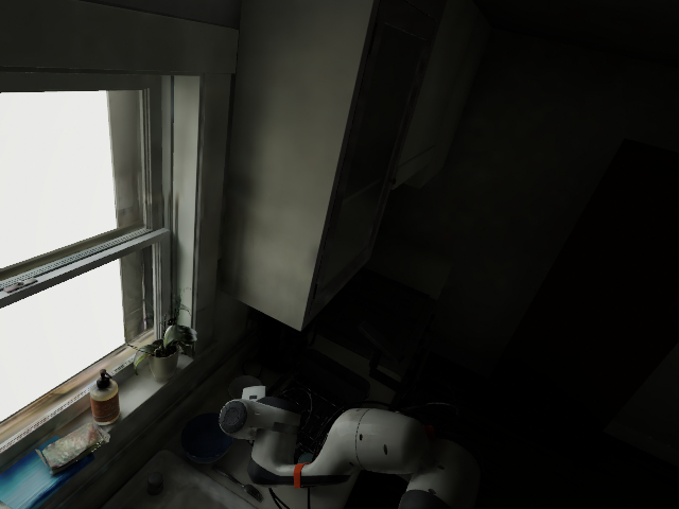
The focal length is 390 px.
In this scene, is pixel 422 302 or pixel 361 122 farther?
pixel 422 302

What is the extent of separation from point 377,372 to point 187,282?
0.665m

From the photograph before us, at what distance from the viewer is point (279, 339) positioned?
1582mm

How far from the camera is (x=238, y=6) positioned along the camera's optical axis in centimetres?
90.7

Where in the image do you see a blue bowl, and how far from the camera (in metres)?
(195, 436), 1.334 metres

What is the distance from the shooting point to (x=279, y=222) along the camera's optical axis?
1.101 metres

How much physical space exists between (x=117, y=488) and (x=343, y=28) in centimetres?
140.3

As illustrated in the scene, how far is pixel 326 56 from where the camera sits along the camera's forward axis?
34.44 inches

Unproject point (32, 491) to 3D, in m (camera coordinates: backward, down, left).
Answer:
(-0.874, 0.537, 0.696)

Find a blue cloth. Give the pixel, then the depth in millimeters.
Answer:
(20, 483), 883 millimeters

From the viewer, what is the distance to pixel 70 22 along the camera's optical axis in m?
0.587

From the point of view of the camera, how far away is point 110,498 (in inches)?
44.10

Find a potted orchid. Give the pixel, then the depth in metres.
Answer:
(161, 361), 1.144 metres

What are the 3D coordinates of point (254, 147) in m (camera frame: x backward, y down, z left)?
(-1.045, -0.289, 0.231)

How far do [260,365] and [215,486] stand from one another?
0.536m

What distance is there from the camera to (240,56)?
96.4 cm

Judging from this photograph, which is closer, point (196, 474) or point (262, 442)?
point (262, 442)

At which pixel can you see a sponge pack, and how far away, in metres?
(62,448), 0.946 metres

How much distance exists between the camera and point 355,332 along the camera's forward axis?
1.995 meters

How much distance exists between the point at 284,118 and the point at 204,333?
0.764 m
